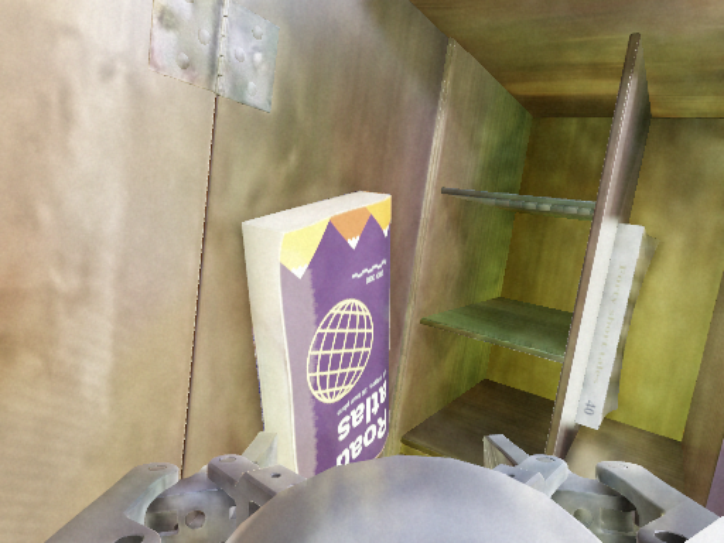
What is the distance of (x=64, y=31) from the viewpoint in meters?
0.16

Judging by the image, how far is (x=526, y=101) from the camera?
531 mm

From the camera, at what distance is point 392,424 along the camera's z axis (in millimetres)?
422

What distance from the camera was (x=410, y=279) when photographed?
0.40m

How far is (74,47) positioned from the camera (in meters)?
0.16

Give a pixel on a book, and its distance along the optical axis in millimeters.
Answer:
[313, 381], 260 millimeters

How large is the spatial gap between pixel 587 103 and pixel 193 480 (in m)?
0.54

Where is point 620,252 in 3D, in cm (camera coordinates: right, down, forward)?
(24.1, -1.8, 43.0)

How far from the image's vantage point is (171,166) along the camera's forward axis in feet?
0.65

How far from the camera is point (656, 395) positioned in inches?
20.93

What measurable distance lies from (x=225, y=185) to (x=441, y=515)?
200 mm

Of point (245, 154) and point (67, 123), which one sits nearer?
point (67, 123)

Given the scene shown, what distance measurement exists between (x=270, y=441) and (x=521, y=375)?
1.693 ft

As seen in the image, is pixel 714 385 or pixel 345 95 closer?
pixel 345 95

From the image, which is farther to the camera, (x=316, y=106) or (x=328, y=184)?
(x=328, y=184)

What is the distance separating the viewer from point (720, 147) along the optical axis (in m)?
0.49

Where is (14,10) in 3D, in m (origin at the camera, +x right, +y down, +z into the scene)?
(-0.109, -0.082, 0.145)

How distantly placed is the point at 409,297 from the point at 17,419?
0.959 feet
